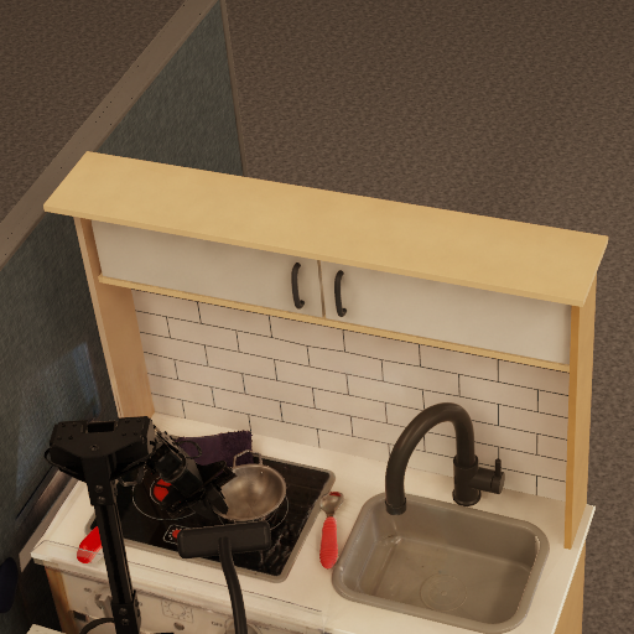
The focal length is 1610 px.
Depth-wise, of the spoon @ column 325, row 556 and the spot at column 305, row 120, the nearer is the spoon @ column 325, row 556.
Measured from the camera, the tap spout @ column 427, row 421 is 191 centimetres away.
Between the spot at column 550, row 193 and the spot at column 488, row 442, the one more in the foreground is the spot at column 488, row 442.
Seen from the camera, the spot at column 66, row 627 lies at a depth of 216 centimetres.
